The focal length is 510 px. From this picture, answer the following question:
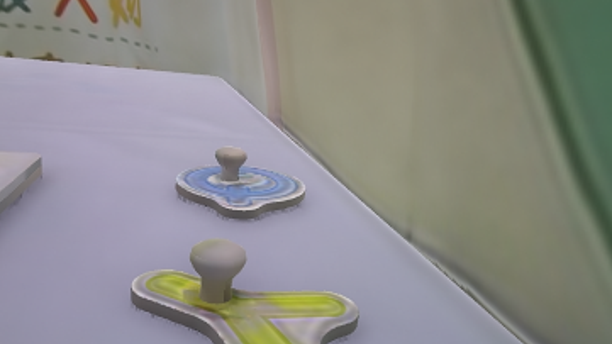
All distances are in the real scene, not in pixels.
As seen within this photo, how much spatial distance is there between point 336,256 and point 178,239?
0.042 m

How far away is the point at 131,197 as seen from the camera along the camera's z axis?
0.162 metres

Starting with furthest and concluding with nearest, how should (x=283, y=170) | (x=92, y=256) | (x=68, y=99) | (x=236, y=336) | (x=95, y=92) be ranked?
(x=95, y=92), (x=68, y=99), (x=283, y=170), (x=92, y=256), (x=236, y=336)

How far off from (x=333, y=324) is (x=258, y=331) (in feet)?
0.048

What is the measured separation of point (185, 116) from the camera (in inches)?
12.38

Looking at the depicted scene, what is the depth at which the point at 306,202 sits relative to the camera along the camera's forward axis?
0.178 m

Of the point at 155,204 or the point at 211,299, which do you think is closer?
the point at 211,299

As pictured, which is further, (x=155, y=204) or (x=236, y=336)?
(x=155, y=204)

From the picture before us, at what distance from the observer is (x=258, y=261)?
127mm

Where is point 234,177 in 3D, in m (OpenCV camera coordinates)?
(-0.025, 0.002, 0.179)

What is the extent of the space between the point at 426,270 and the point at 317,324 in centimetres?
4.8

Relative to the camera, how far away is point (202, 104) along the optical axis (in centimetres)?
36.9

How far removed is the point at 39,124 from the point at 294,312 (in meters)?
0.199

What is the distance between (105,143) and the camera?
0.226 metres

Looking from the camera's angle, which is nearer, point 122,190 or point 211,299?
point 211,299

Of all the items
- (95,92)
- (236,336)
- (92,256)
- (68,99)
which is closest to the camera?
(236,336)

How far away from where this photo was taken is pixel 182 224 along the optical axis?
145 millimetres

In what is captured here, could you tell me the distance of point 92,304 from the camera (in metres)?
0.100

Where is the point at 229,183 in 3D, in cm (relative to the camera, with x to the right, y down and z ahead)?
(-2.6, 0.4, 17.6)

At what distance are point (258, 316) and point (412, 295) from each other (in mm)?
41

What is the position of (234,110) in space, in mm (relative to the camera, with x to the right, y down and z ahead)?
(-49, -42, 356)

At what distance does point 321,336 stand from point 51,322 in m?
0.049

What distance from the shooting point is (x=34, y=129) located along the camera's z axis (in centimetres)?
23.4
